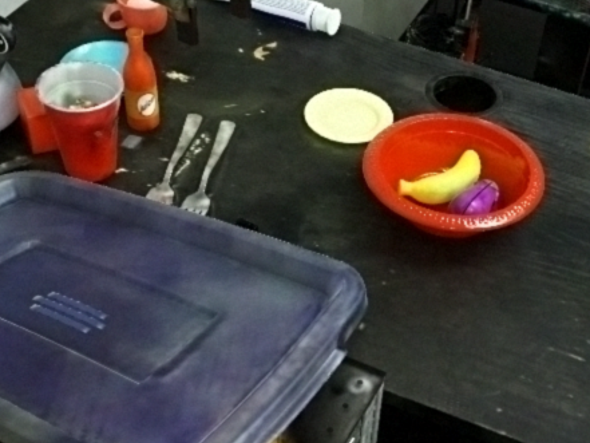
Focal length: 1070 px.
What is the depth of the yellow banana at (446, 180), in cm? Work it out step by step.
Physical size ≈ 7.8 cm
Endpoints: (411, 196), (480, 166)
Apparent size = sqrt((480 - 411)^2 + (196 - 166)^2) = 75 px
Distance from the camera = focal length * physical size / apparent size = 1070 * 7.8 / 75 = 111.3 cm
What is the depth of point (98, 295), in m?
0.779
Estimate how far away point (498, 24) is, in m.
2.707
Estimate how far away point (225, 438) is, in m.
0.658
